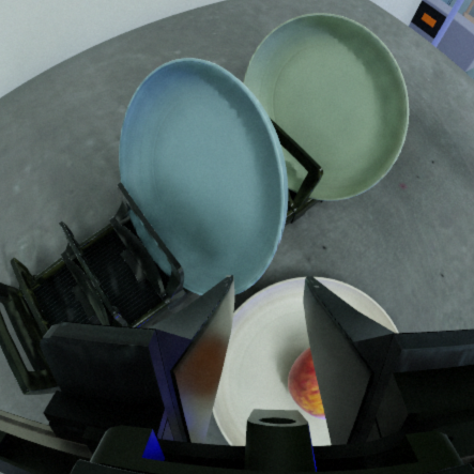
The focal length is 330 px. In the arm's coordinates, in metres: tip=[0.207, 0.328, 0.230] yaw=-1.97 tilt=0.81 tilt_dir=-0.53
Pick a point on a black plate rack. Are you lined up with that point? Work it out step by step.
Black plate rack: at (106, 285)
Going straight down, the gripper lands at: (238, 336)
Gap right in the image ≈ -0.135 m
Gap up in the image ≈ 0.041 m
Image right, in the arm's axes = (cos(yaw), sin(yaw)) = (cos(-1.97), sin(-1.97)) = (-0.389, -0.921)
Image up, in the arm's axes = (-sin(yaw), cos(yaw)) = (0.921, -0.389)
Move = gap right × image right + gap up × image up = -0.135 × (-0.389, -0.921) + 0.041 × (0.921, -0.389) = (0.090, 0.108) m
Goal = tip + move = (0.207, 0.328) + (0.090, 0.108) = (0.297, 0.436) m
Length of the move = √(0.090² + 0.108²) = 0.141 m
Lined up (within 0.02 m)? 0.141 ≥ 0.02, so no
